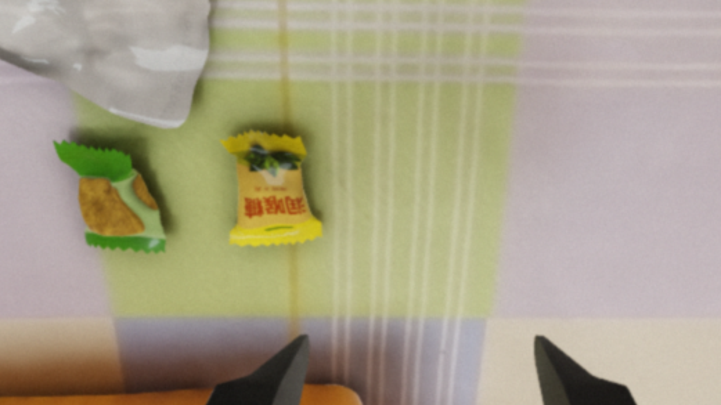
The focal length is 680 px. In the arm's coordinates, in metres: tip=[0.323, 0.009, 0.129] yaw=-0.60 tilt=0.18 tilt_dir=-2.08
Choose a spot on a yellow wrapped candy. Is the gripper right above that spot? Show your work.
Yellow wrapped candy: pixel (287, 212)
Where the gripper would land: (418, 196)
Error right in the picture ≈ -0.043 m
Error up in the picture ≈ -0.001 m
Picture right, in the arm's axes = (cos(yaw), sin(yaw)) = (cos(-0.60), sin(-0.60)) = (0.825, -0.565)
Picture up, in the arm's axes = (-sin(yaw), cos(yaw)) = (0.565, 0.825)
Move = error right × picture right + error up × picture up = -0.043 × (0.825, -0.565) + (-0.001) × (0.565, 0.825) = (-0.036, 0.023) m
Goal = tip + move = (0.323, 0.009) + (-0.036, 0.023) = (0.287, 0.032) m
Distance to move = √((-0.036)² + 0.023²) = 0.043 m
Lined up (within 0.02 m)? 0.043 ≥ 0.02, so no
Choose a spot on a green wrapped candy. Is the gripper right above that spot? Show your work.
Green wrapped candy: pixel (122, 209)
Where the gripper would land: (418, 196)
Error right in the picture ≈ -0.094 m
Error up in the picture ≈ 0.005 m
Picture right, in the arm's axes = (cos(yaw), sin(yaw)) = (cos(-0.60), sin(-0.60)) = (0.825, -0.565)
Picture up, in the arm's axes = (-sin(yaw), cos(yaw)) = (0.565, 0.825)
Move = error right × picture right + error up × picture up = -0.094 × (0.825, -0.565) + 0.005 × (0.565, 0.825) = (-0.075, 0.057) m
Goal = tip + move = (0.323, 0.009) + (-0.075, 0.057) = (0.248, 0.066) m
Distance to move = √((-0.075)² + 0.057²) = 0.094 m
Lined up (within 0.02 m)? 0.094 ≥ 0.02, so no
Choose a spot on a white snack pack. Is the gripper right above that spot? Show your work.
White snack pack: pixel (24, 15)
Where the gripper would land: (418, 196)
Error right in the picture ≈ -0.107 m
Error up in the picture ≈ 0.068 m
Picture right, in the arm's axes = (cos(yaw), sin(yaw)) = (cos(-0.60), sin(-0.60)) = (0.825, -0.565)
Picture up, in the arm's axes = (-sin(yaw), cos(yaw)) = (0.565, 0.825)
Move = error right × picture right + error up × picture up = -0.107 × (0.825, -0.565) + 0.068 × (0.565, 0.825) = (-0.050, 0.117) m
Goal = tip + move = (0.323, 0.009) + (-0.050, 0.117) = (0.273, 0.126) m
Distance to move = √((-0.050)² + 0.117²) = 0.127 m
Lined up (within 0.02 m)? 0.127 ≥ 0.02, so no
